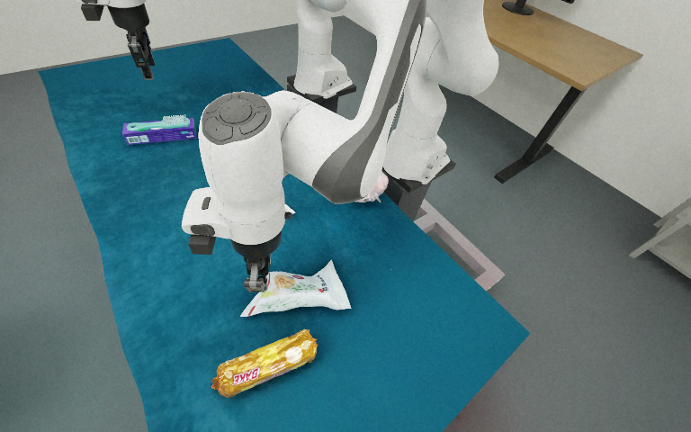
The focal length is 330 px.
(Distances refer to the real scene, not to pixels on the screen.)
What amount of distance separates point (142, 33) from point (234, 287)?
65.8cm

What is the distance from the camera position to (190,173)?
2.912 feet

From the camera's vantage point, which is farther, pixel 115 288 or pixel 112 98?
pixel 112 98

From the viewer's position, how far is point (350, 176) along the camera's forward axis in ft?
1.203

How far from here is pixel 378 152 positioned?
0.380m

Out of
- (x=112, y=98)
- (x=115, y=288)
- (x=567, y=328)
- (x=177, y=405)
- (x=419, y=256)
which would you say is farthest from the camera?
(x=567, y=328)

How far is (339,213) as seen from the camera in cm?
86.1

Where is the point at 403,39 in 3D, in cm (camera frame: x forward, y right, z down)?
(35.3, 6.3, -19.1)

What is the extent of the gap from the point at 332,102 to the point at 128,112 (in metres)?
0.675

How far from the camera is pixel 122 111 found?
3.336 ft

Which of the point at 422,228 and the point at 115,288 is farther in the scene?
the point at 422,228

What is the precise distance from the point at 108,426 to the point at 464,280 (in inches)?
49.45

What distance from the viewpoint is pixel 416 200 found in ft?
3.480

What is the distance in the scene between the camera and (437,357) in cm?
65.6

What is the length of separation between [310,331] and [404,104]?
58.5cm

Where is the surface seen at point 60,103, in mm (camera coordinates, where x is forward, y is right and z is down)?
(1003, -877, -345)

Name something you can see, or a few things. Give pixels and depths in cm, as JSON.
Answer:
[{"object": "white snack bag", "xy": [294, 286], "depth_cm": 64.9}, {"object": "gold snack pack", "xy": [273, 366], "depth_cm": 55.7}]

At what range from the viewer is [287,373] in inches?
23.79
